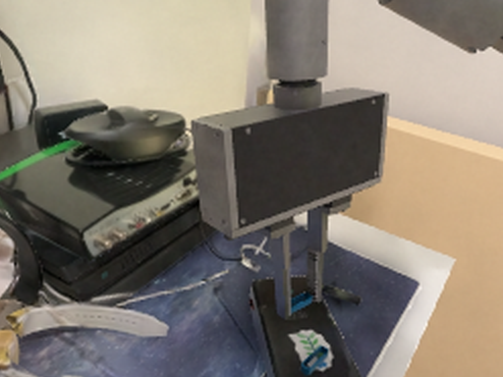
Does the glossy oval gadget fit in 20 centimeters of space side to side? (Y/N)
=> Y.
distance from camera to the glossy oval gadget? Give it in cm.
=> 48.8 centimeters.
how far away is the black set top box from the camera in this shot
Give it in cm.
=> 43.8 centimeters.
Could you tell me how long the glossy oval gadget is in the real world? Give it in cm.
=> 13.0 centimeters.
how far away is the glossy oval gadget located at column 121, row 131 from the black set top box located at column 121, row 212
Give it in cm.
=> 10.4 centimeters.
